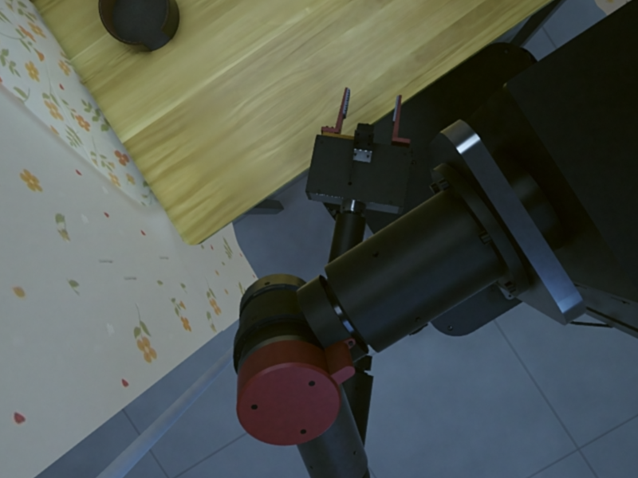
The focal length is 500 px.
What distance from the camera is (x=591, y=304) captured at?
2.559ft

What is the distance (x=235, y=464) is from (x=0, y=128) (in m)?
1.390

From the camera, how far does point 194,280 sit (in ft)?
2.971

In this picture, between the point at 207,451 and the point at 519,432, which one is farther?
the point at 207,451

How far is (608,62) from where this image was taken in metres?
0.286

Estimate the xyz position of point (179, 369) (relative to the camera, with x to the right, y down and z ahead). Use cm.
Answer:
(-46.5, 43.5, 168.1)

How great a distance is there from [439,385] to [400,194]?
1.078 m

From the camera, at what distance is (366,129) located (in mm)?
687

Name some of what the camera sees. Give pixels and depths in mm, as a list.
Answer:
- dark round coaster holder [153, 7]: 872 mm

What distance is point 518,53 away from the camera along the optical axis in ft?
4.014

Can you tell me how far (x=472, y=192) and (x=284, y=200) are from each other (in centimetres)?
129.6

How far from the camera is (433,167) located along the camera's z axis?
0.438m

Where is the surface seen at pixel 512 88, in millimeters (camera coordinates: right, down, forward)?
(114, -89, 293)

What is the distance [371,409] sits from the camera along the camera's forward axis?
5.318 ft

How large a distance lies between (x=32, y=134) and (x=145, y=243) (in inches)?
8.57

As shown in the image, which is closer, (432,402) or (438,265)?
(438,265)

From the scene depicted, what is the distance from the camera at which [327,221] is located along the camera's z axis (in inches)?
63.18

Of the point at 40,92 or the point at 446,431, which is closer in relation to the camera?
the point at 40,92
